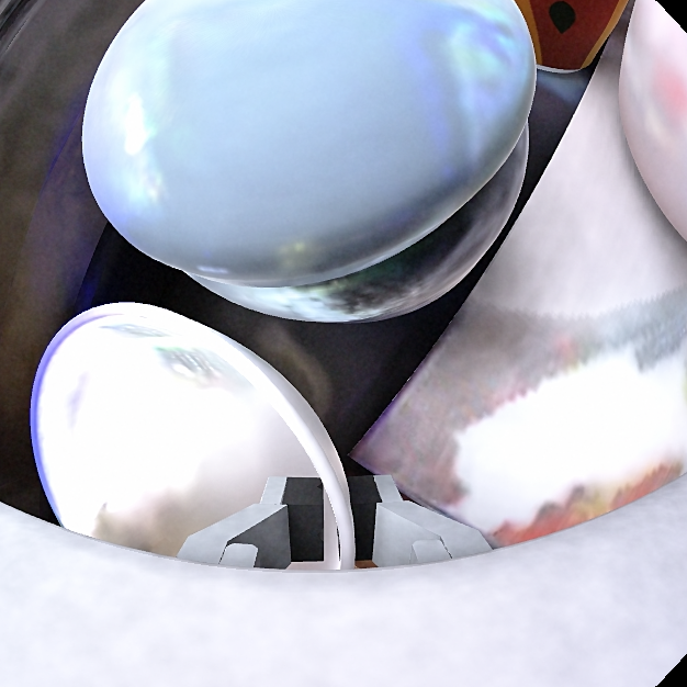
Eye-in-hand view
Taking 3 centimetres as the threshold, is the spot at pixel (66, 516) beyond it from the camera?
Yes
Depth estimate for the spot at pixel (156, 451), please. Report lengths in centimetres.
12 centimetres
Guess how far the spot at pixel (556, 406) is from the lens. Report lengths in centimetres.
13 centimetres
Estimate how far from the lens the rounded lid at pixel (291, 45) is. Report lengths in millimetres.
37 millimetres
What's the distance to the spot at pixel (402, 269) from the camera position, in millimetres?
62 millimetres
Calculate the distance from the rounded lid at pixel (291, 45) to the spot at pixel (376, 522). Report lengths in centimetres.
9 centimetres
